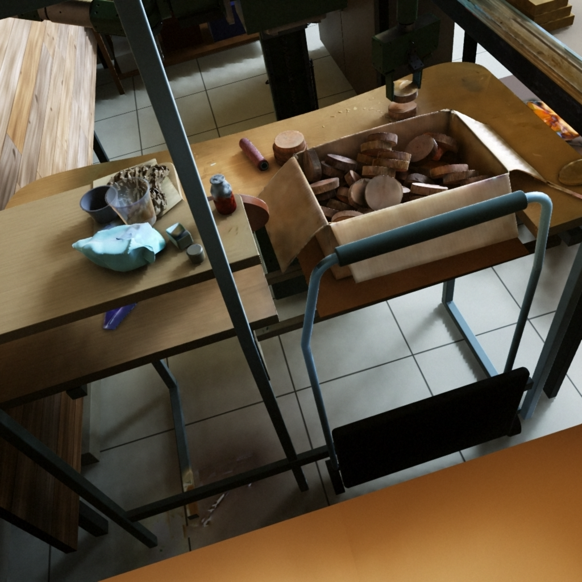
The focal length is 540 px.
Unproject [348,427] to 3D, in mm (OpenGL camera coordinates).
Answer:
(138, -329, -1309)

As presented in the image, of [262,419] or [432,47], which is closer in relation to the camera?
[432,47]

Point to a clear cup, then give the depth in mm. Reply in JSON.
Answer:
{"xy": [128, 192], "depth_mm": 966}

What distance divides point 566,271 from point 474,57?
3.432 feet

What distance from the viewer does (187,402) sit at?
73.97 inches

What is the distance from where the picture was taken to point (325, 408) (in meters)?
1.781

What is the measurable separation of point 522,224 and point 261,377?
1492mm

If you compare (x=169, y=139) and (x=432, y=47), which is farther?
(x=432, y=47)

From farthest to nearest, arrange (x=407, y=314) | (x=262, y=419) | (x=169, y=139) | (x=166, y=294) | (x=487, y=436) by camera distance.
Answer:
(x=407, y=314) > (x=262, y=419) > (x=487, y=436) > (x=166, y=294) > (x=169, y=139)

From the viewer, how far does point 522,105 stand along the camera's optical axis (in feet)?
4.303

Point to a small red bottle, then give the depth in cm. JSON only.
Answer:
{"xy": [220, 202], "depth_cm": 93.9}

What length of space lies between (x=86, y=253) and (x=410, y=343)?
4.201ft

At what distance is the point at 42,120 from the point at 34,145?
18.8 centimetres

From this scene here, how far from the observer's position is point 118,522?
1.402 metres

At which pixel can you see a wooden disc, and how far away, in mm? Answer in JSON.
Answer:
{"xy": [409, 94], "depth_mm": 1302}

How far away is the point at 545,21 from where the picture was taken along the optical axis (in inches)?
49.66

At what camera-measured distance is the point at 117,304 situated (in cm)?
88.6

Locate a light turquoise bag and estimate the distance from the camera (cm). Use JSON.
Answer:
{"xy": [125, 252], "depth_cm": 85.5}

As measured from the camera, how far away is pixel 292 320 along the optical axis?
112.5 centimetres

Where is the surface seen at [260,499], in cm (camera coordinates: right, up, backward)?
(-9.1, -62.4, -162.7)

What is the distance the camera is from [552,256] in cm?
202.7
